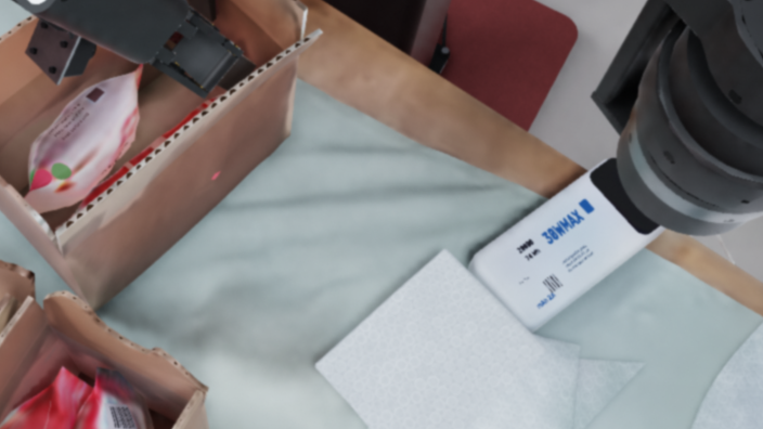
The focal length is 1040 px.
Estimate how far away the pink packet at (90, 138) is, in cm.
74.1
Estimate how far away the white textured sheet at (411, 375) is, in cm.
74.7
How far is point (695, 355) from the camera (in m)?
0.758
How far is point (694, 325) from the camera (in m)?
0.767
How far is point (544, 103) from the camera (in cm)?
142.2
